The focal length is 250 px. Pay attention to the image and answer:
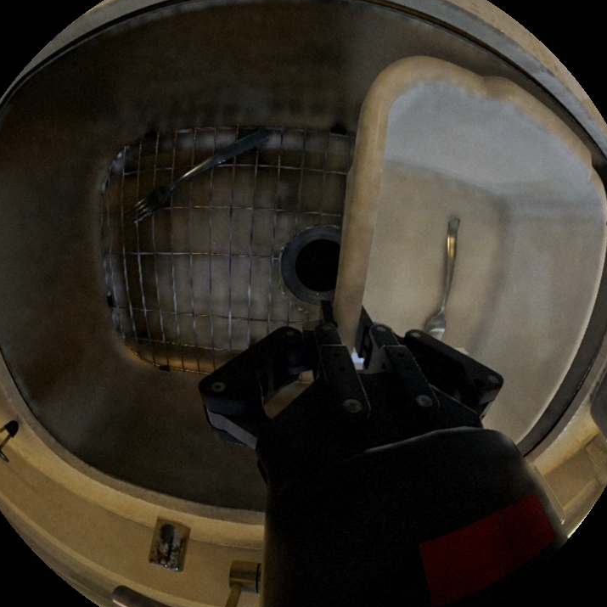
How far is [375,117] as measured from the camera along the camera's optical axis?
9.4 cm

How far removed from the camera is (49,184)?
0.16 metres

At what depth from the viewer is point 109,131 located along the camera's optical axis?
0.18 meters

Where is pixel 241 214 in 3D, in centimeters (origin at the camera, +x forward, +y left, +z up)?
(30.5, 8.1, 11.8)

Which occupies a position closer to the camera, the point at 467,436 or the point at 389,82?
the point at 467,436

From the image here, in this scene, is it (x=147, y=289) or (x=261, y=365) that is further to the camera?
(x=147, y=289)

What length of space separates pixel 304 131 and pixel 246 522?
42.9cm

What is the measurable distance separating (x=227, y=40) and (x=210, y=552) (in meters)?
0.52

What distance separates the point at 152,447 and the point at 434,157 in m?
0.49

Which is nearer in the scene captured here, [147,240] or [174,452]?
[174,452]

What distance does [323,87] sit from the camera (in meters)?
0.15

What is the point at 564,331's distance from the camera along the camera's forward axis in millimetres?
181

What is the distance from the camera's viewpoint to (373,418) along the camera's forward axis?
0.07 meters

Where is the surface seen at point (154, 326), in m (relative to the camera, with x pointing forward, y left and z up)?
(0.348, 0.238, -0.037)

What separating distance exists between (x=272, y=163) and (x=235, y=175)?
0.05m

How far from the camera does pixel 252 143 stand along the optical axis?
241 millimetres

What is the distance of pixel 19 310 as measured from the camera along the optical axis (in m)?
0.15

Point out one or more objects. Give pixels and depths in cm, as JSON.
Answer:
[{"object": "metal sink grid", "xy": [333, 132], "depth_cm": 24.3}, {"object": "fork", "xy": [255, 137], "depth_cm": 23.9}]
